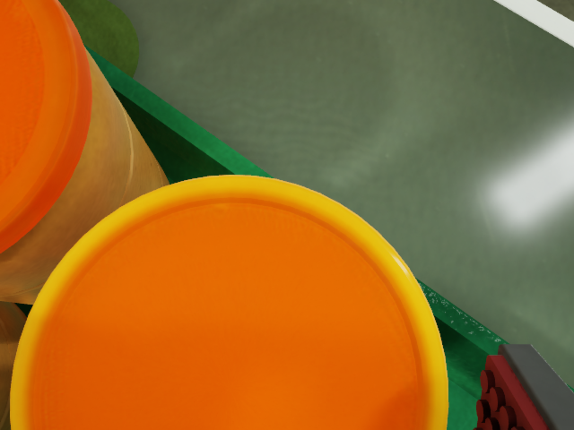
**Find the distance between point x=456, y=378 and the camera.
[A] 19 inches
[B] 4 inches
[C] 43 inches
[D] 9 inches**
D

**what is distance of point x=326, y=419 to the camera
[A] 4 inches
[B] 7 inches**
A

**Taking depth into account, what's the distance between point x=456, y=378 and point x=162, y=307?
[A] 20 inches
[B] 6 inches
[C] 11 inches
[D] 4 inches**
B

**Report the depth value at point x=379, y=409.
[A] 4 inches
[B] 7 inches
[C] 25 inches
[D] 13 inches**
A

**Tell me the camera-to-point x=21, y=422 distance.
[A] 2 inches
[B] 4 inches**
B

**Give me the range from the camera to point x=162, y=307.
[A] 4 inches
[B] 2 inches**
A

